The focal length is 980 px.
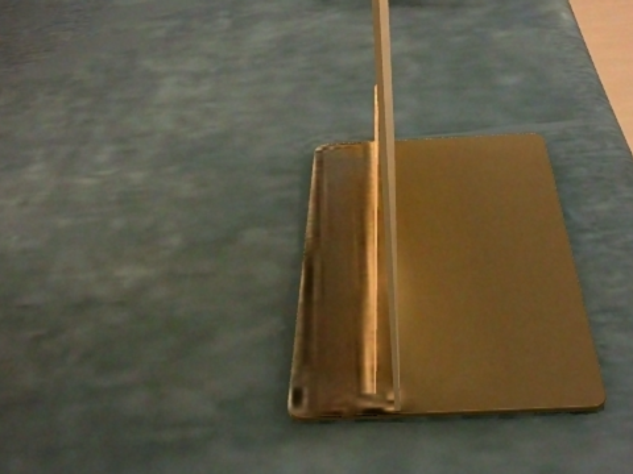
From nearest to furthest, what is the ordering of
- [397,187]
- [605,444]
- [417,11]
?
1. [605,444]
2. [397,187]
3. [417,11]

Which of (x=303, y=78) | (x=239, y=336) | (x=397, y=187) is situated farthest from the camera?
(x=303, y=78)

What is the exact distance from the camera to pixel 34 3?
54.8 centimetres

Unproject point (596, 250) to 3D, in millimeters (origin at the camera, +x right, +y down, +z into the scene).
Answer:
(98, 5, 341)

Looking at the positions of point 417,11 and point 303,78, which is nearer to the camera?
point 303,78

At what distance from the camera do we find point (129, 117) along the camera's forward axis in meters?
0.440

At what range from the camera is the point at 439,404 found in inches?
11.35

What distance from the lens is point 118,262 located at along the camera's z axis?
1.177ft

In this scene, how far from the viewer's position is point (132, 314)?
0.336m

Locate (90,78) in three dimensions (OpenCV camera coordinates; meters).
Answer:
(-0.109, -0.077, 0.473)

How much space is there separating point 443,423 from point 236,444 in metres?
0.061

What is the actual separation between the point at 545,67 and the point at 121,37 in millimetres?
214

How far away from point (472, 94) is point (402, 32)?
0.228ft

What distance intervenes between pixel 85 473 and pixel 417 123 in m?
0.208

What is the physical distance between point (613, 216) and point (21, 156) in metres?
0.246

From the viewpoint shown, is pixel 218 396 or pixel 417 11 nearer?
pixel 218 396

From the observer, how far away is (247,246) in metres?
0.359

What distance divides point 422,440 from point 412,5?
0.937ft

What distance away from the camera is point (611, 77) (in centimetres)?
187.0

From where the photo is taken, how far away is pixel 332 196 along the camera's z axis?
1.229 ft

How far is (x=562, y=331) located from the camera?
0.308m

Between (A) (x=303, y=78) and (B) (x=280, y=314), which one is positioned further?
(A) (x=303, y=78)

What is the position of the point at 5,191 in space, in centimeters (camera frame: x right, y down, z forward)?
(-12.7, -1.9, 40.2)
